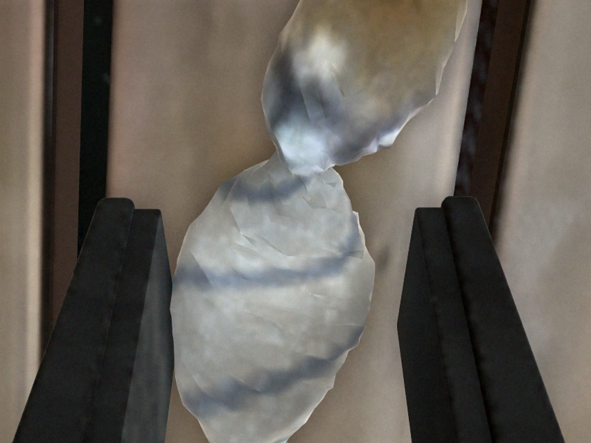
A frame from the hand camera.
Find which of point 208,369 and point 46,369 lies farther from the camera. The more distant is point 208,369.
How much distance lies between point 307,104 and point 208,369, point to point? About 36 mm.
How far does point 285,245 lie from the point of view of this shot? Looks like 86 mm.
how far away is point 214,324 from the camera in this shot 91 mm.
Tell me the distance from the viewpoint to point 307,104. Roughly 78 mm from the viewpoint.
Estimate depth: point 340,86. Approximately 78 mm.
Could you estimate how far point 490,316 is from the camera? About 76 mm.
